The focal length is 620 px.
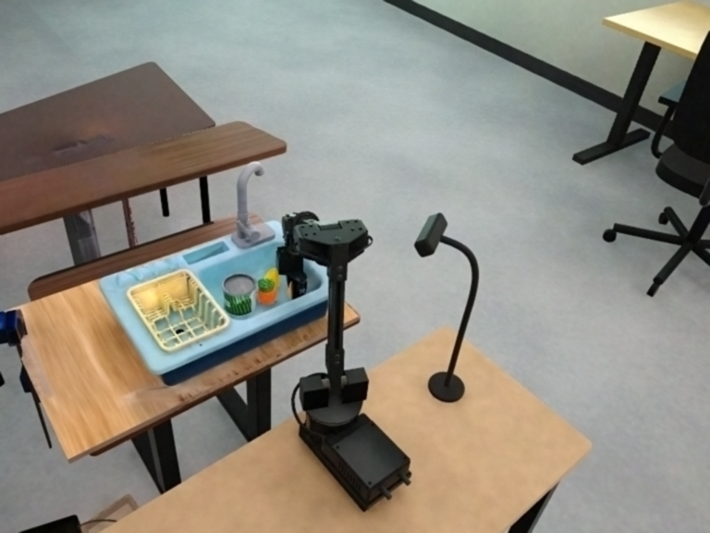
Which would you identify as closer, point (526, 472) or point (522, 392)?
point (526, 472)

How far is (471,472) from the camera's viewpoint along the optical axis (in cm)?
106.8

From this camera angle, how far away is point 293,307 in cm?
115.4

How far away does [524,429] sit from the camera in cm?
114.7

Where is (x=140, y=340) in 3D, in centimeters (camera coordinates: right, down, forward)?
(-36.9, 12.8, 105.8)

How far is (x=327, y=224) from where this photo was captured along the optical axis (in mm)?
897

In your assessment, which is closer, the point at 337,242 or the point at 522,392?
the point at 337,242

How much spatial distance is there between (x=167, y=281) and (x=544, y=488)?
30.77 inches

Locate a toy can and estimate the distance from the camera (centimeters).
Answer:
[244,304], 118.4 centimeters

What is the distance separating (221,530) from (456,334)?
622 mm

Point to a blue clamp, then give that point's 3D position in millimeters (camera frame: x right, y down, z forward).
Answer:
(11, 319), at (-604, 93, 1083)

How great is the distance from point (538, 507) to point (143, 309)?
863 mm

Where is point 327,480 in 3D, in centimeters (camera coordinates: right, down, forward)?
(-4.6, 35.9, 103.2)

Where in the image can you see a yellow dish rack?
(159,291)

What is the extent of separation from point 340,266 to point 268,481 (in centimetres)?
40.8

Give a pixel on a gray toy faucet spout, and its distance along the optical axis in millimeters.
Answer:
[256, 167], 1230 millimeters

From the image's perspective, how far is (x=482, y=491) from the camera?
3.417ft

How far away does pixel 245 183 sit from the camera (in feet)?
3.963

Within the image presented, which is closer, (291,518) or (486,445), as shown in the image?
(291,518)

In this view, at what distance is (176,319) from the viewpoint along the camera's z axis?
3.864ft

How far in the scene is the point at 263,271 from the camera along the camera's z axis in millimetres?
1309

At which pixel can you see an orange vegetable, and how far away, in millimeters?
(263, 292), 1219 millimeters
